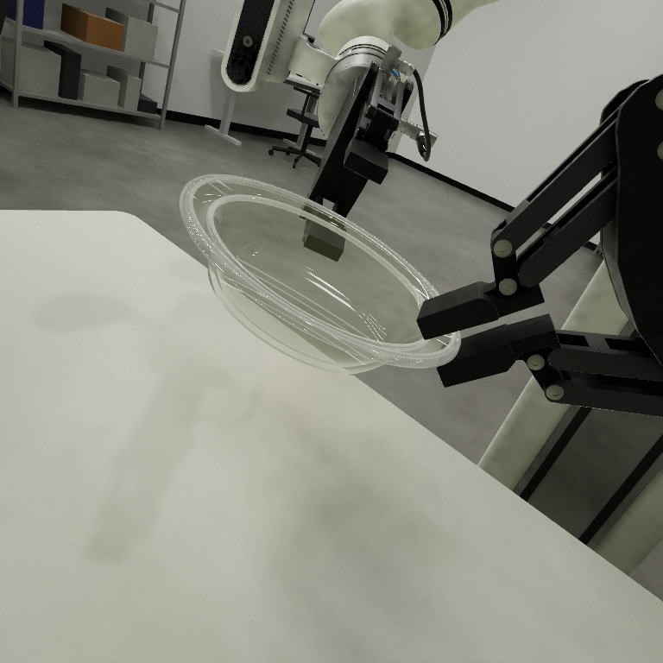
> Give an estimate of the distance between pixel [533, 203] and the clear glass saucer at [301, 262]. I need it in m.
It comes to 0.085 m.
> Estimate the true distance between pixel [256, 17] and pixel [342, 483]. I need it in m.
I'd say 0.314 m.
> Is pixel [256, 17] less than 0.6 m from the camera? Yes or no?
yes
